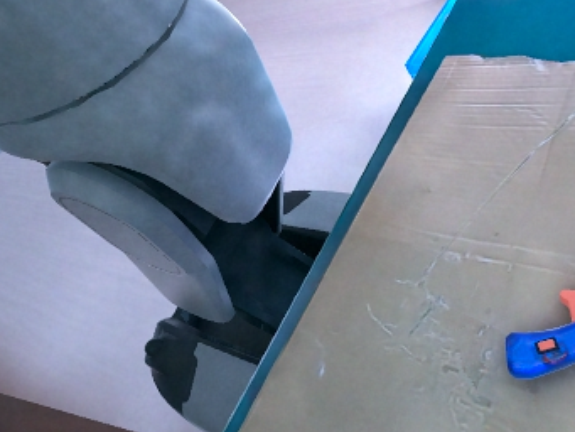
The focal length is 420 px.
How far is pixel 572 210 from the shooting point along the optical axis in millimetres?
279

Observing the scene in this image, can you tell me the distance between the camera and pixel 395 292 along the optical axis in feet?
1.061

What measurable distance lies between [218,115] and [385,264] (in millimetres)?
204

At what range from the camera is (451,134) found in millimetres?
396

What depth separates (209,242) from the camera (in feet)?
2.692

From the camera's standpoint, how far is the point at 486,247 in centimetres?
30.3

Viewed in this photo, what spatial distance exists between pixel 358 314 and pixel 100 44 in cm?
27.0

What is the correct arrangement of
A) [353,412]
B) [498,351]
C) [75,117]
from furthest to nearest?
[75,117] → [353,412] → [498,351]

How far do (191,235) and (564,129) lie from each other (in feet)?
1.303

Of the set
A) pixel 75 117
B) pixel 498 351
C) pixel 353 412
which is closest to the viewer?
pixel 498 351

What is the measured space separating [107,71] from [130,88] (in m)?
0.018

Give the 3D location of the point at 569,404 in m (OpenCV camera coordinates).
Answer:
(0.166, 0.112, 0.208)

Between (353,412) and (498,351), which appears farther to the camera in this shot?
(353,412)

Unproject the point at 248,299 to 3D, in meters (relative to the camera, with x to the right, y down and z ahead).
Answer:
(-0.060, 0.166, 0.854)

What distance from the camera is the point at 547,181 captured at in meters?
0.307

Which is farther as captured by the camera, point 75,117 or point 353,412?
point 75,117

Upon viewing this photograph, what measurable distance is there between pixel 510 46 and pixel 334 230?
28.8cm

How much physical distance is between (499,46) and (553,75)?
0.328 feet

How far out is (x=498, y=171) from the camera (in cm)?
34.1

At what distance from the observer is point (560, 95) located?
353mm

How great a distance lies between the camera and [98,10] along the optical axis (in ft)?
1.172

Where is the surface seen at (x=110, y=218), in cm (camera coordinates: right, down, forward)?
(-15.9, 0.7, 48.1)
